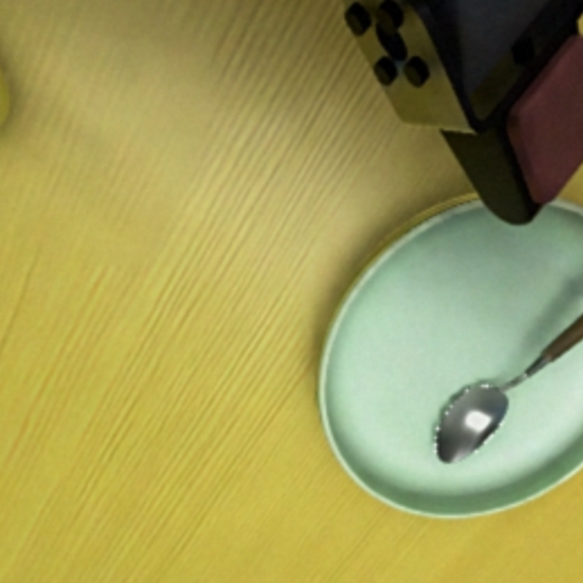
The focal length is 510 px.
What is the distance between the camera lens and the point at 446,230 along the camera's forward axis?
280 millimetres

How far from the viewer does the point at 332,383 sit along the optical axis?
0.300 m

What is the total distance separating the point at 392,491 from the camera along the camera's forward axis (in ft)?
1.020

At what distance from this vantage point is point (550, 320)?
0.974ft

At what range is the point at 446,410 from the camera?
1.029 feet

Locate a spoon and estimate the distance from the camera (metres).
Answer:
(467, 424), 0.314 metres

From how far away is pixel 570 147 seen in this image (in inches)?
3.86

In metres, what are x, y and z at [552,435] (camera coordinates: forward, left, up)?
(0.318, -0.190, -0.105)

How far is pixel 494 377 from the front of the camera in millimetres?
307

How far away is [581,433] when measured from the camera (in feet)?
1.015

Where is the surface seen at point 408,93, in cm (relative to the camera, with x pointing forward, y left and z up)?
(9.8, -2.3, 3.1)
